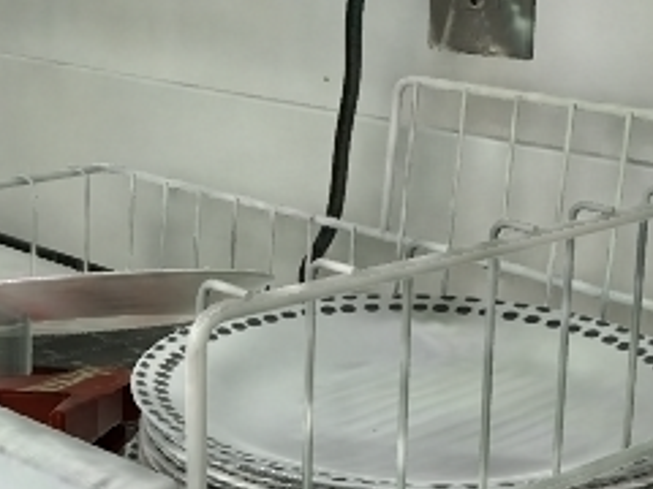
Operator: the spot at (x=254, y=232) further than 2000 mm from cam
a: Yes b: No
Robot: b: No
Operator: Is the spot at (x=608, y=373) at less than 300 mm from the camera?
a: No b: Yes
Robot: a: No
Operator: Find the real distance, not the image one, between the spot at (x=458, y=338) and the spot at (x=374, y=131).
a: 88 mm b: 131 mm c: 195 mm
Robot: c: 195 mm
